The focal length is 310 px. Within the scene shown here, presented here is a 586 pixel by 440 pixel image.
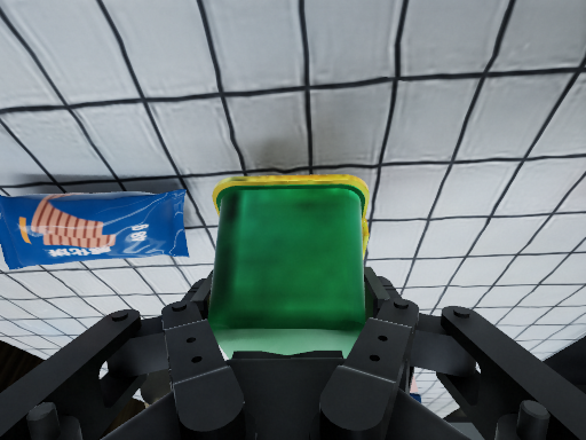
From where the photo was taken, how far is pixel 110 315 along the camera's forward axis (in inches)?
4.19

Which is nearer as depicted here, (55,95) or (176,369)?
(176,369)

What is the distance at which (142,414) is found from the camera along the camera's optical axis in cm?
6.8

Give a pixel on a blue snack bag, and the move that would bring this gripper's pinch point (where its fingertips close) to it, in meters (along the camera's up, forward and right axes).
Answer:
(123,235), offset (0.024, 0.022, -0.096)

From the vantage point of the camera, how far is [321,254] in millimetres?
119

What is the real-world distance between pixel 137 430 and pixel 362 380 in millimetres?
47

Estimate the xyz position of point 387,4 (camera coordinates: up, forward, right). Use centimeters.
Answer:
(8.0, 11.5, 3.5)

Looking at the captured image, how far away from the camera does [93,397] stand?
0.280 ft

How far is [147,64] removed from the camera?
133 millimetres

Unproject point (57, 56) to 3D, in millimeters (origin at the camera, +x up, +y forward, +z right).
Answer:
(69, 131, -99)

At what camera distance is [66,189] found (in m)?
0.190

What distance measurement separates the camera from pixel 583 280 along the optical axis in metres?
0.260

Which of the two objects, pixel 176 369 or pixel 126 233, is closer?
pixel 176 369

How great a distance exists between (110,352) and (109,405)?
17mm

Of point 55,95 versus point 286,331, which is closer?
point 286,331

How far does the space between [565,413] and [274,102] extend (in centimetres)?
13.9

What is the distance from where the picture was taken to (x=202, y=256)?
24.4 centimetres

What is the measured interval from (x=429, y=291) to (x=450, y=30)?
22.1 cm
